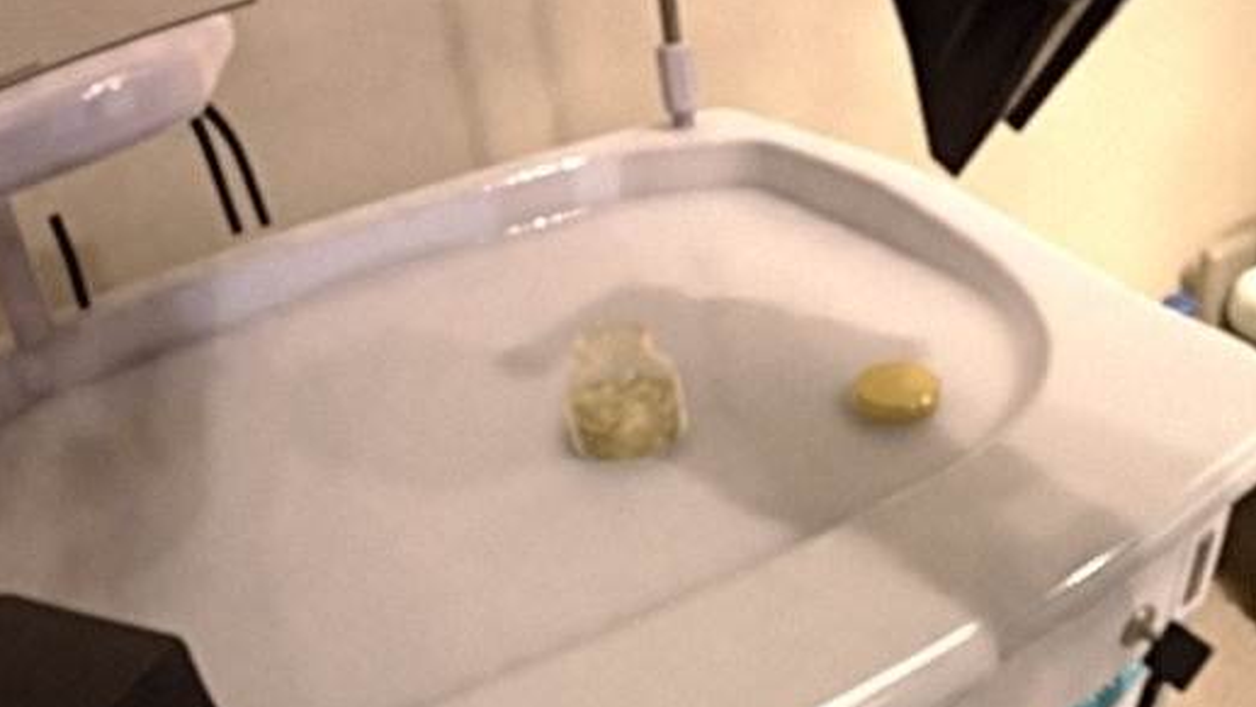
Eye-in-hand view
Prompt: Can I get the width of the bottle at pixel (620, 399)?
Response: 47 millimetres

Prompt: Tell me how far into the scene the bottle at pixel (620, 399) sits, measured from the camera.
Response: 342 millimetres

